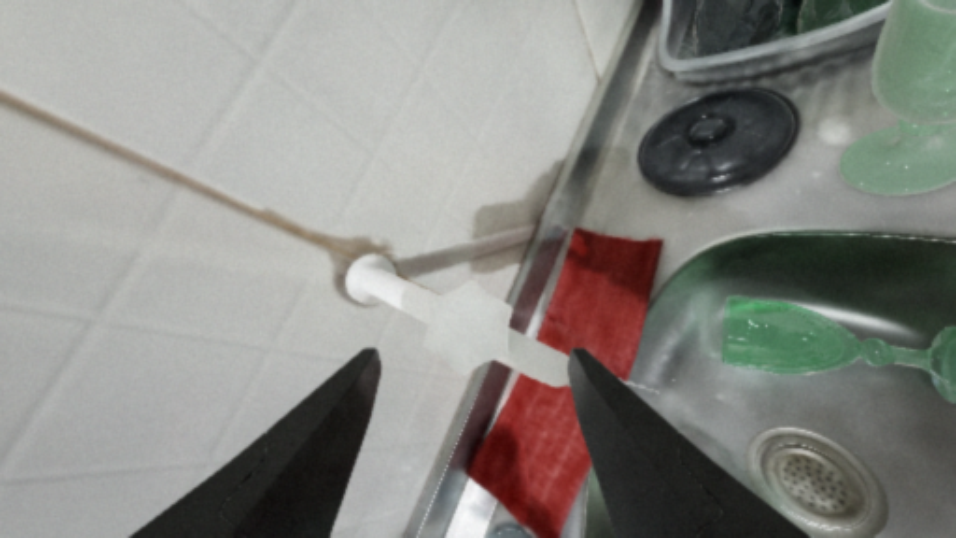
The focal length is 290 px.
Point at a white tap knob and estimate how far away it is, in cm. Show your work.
Location: (460, 329)
Opposite edges: (424, 347), (511, 307)
Apparent span = sqrt((511 - 424)**2 + (347 - 307)**2) = 96 px
True span ~ 3.0 cm
Depth = focal length * true span / apparent span = 290 * 3.0 / 96 = 9.1 cm
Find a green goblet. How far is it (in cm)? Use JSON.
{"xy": [794, 339], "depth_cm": 27.2}
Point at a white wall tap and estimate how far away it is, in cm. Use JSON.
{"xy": [379, 284], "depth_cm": 18.9}
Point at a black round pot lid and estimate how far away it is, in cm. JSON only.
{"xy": [719, 146], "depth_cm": 30.7}
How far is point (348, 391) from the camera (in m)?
0.074
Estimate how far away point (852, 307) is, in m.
0.300
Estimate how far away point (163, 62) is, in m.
0.127
